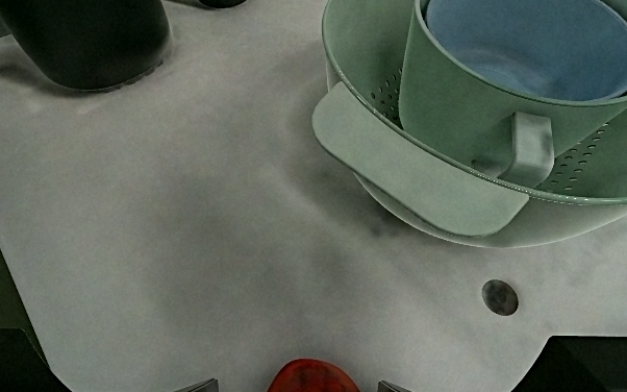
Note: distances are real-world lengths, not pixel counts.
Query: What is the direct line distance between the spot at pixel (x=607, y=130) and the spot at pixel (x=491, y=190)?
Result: 193 mm
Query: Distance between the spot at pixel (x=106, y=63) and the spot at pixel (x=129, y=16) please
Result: 38 mm
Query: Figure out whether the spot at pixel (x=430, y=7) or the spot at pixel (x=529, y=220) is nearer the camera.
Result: The spot at pixel (x=529, y=220)
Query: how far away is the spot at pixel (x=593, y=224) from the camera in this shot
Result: 130 mm
